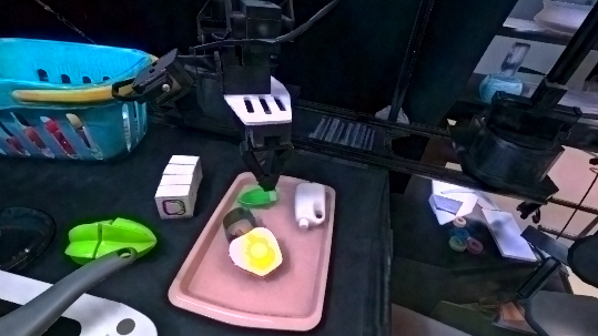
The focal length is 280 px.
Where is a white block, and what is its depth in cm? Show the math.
Location: (170, 195)
Edges: (173, 185), (175, 218)
Apparent size = √((175 − 173)² + (218 − 185)²) = 33 px
Physical size ≈ 4.2 cm
Distance = focal length × physical size ÷ apparent size = 280 × 4.2 ÷ 33 = 35.6 cm
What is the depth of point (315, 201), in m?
0.373
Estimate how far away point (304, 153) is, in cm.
51.6
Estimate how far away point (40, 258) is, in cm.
29.4
